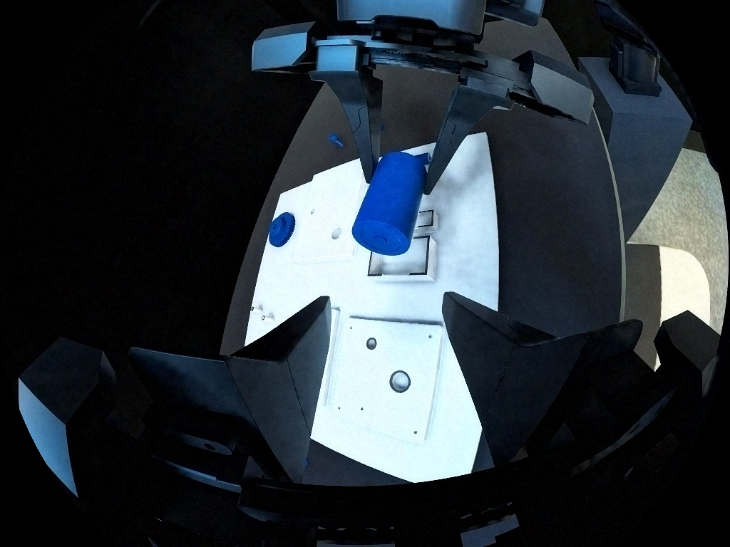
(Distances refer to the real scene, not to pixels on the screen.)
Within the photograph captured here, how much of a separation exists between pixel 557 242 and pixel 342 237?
23.8cm

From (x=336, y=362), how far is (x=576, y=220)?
11.45 inches

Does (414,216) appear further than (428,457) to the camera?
No

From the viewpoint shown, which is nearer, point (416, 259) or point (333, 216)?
point (416, 259)

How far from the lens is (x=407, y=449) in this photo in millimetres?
202

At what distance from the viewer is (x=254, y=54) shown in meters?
0.095

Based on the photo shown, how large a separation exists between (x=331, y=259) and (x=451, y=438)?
0.809ft

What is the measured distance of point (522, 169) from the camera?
219 millimetres

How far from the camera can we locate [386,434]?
21.9 cm

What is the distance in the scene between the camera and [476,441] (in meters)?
0.171

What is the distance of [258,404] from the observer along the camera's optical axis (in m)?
0.043

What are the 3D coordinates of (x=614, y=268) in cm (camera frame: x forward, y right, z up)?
(14.5, 21.4, 0.5)

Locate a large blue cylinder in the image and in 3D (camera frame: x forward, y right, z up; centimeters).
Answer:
(396,187), at (13.3, 1.7, 4.7)

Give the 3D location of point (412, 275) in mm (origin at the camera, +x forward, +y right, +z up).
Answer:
(237, 44, -2)

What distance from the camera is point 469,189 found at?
0.801 ft

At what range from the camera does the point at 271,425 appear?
0.155 ft

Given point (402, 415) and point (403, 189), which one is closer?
point (403, 189)

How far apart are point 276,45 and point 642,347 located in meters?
0.927
